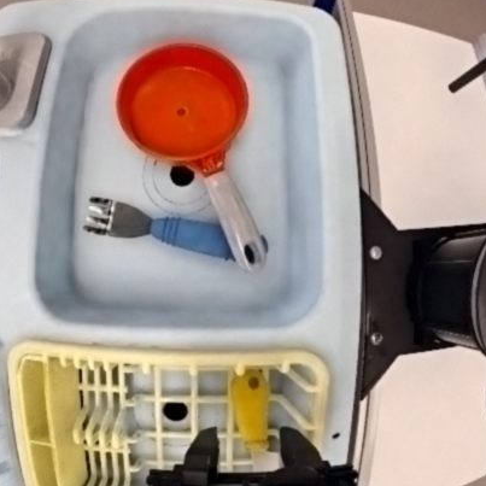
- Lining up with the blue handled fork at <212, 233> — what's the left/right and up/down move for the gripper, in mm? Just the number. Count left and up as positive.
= (23, 131)
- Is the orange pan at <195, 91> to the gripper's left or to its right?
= left
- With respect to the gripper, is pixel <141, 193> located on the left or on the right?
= left
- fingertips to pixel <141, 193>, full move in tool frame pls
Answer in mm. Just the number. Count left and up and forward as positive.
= (76, 161, 53)
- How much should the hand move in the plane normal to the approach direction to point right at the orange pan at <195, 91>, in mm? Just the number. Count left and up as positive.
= (37, 240)
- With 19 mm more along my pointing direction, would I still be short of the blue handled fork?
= yes
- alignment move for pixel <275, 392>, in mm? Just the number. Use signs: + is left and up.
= (-22, 15)
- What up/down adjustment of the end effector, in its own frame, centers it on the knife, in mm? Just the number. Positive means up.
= 11
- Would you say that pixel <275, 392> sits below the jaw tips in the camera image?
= no
